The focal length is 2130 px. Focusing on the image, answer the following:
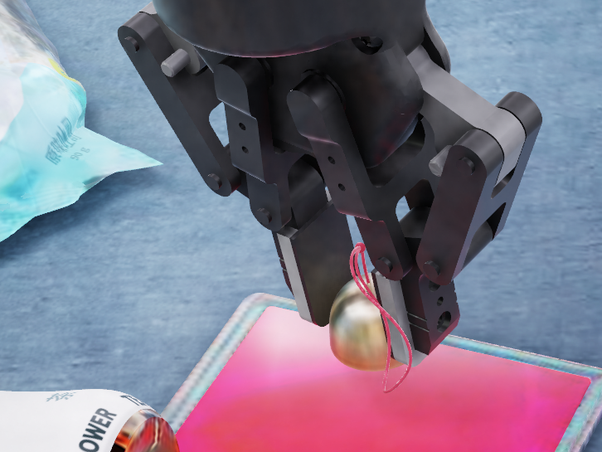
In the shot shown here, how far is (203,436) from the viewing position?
0.658 m

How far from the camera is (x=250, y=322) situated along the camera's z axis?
2.282 ft

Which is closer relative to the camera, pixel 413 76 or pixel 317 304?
pixel 413 76

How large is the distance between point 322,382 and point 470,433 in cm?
5.4

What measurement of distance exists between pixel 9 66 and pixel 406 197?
0.238 m

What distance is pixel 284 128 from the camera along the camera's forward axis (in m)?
0.581

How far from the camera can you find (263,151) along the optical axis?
0.586 meters

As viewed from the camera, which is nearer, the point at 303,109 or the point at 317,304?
the point at 303,109

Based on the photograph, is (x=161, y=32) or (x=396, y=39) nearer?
(x=396, y=39)

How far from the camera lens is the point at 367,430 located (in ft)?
2.125

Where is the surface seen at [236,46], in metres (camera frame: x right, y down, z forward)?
(-0.016, -0.044, 0.526)

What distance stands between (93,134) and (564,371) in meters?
0.218

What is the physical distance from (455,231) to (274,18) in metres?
0.079

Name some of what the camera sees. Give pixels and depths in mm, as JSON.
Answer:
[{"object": "small gold bell", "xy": [351, 335], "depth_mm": 623}]

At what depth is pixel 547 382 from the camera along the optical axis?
650mm

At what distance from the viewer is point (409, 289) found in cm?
59.7

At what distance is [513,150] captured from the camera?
0.538 m

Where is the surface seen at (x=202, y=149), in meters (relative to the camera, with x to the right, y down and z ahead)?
(-0.028, -0.022, 0.615)
